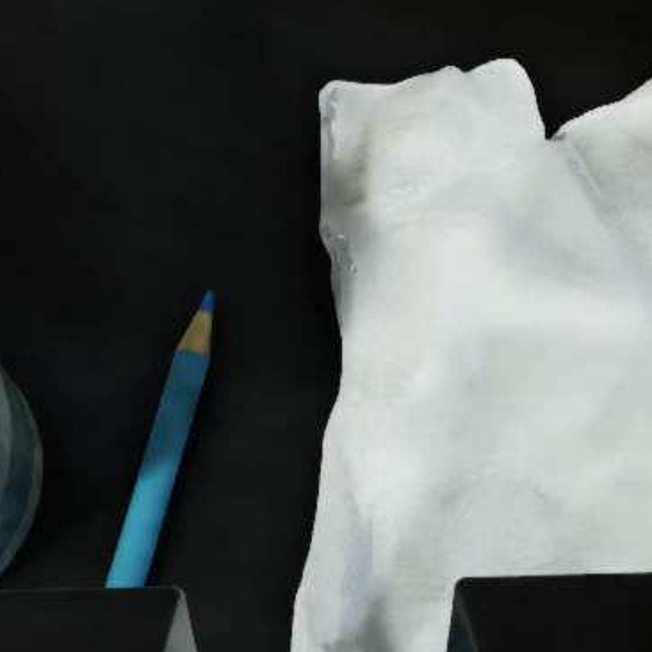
The actual distance between the blue pencil at <164, 428> and the spot at <620, 291> is close to 92 millimeters.
With the spot at <585, 435> set to zero depth, the spot at <517, 22> sits at 49 millimeters.
The spot at <433, 373> and the spot at <517, 22> are 97 millimeters apart.
From the lens, the blue pencil at <164, 428> is about 167 millimeters away.
The camera is separated from the spot at <579, 392> by 158 millimeters.
The spot at <481, 472> and the spot at <585, 435> sit about 20 millimeters from each other.
